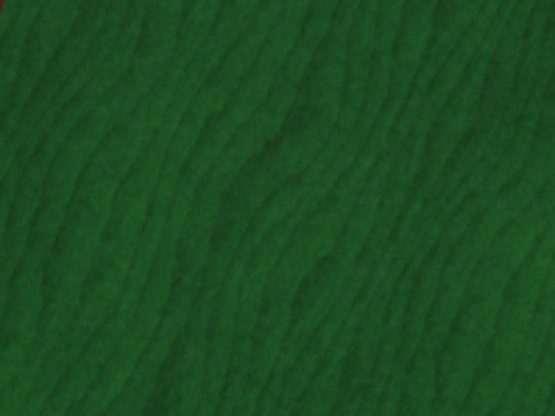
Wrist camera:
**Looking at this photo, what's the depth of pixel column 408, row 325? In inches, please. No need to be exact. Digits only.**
10

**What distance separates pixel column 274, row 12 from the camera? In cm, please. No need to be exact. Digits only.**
24

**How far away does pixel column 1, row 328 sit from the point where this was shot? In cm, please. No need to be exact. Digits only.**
24

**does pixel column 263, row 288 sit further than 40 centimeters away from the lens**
Nope.

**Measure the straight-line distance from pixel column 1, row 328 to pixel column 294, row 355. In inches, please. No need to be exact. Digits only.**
2

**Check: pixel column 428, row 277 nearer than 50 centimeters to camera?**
Yep.

